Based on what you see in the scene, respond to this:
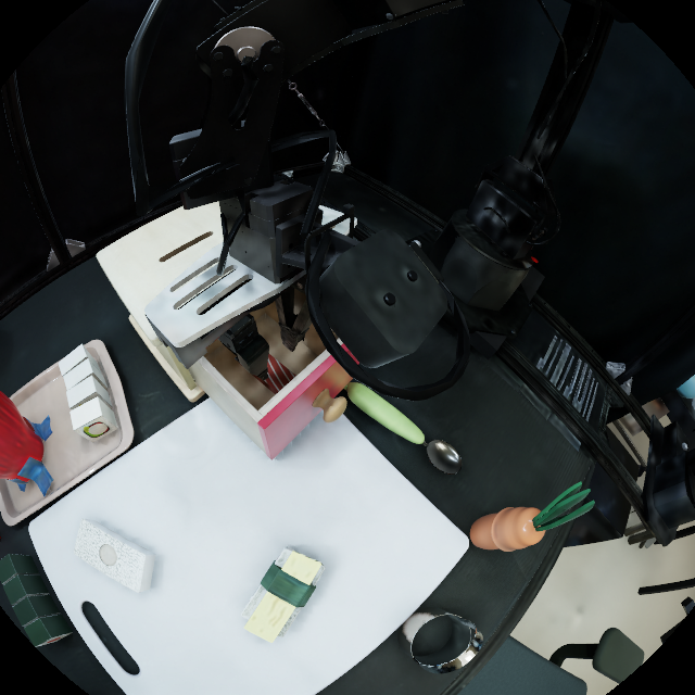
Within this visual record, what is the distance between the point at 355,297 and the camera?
10.7 cm

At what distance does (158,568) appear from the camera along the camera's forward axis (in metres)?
0.16

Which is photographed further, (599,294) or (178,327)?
(599,294)

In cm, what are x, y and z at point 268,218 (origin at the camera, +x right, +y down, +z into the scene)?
(-3.5, -5.7, 12.0)

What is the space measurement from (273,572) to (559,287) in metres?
0.61

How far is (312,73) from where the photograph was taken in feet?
1.30

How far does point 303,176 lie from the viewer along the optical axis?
57.1 cm

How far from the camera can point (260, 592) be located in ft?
0.52

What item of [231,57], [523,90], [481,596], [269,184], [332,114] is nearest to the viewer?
[231,57]

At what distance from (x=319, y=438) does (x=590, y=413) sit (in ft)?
1.34

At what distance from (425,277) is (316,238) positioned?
0.05 m

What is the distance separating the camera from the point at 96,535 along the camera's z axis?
14.7cm

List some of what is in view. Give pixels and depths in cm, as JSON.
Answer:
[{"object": "small silver container", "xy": [462, 656], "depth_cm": 11.3}, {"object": "orange carrot", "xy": [517, 534], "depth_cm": 17.4}, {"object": "white block", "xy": [111, 557], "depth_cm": 14.2}]

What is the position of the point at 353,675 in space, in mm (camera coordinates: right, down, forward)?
(5, 278, 141)

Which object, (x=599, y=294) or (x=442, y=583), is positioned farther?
(x=599, y=294)

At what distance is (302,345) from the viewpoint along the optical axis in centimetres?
30.8

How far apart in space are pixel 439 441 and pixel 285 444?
5.96 inches

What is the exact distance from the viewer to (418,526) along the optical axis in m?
0.23
